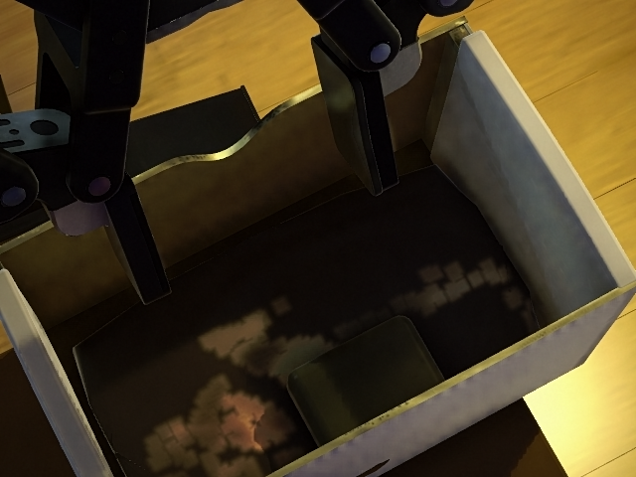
Operator: As seen in the photo, which lies farther from the camera: pixel (632, 375) or pixel (22, 339)?
A: pixel (632, 375)
B: pixel (22, 339)
Robot: A
Operator: Camera-to-pixel (254, 45) range?
A: 956.6 centimetres
B: 2012.9 centimetres
C: 454.6 centimetres
D: 216.1 centimetres
Robot: D
Operator: In this picture, how far from the camera is pixel (115, 353)?
A: 49.8 centimetres
B: 31.6 centimetres
Robot: A
Operator: How far from the camera would you say pixel (154, 32) is?
A: 57.9 centimetres
B: 36.6 centimetres
Robot: B
Operator: When you look at this picture and think about how far things are from the camera, which would you say is nearer, pixel (565, 7) or pixel (369, 210)?
A: pixel (565, 7)
B: pixel (369, 210)
Robot: B
Operator: Can you estimate how far pixel (115, 353) is from pixel (254, 45)?
A: 84.9 centimetres
B: 168.3 centimetres
Robot: B
Operator: what is distance between pixel (565, 7) and pixel (154, 32)
A: 351.6 centimetres
B: 186.8 centimetres
Robot: B
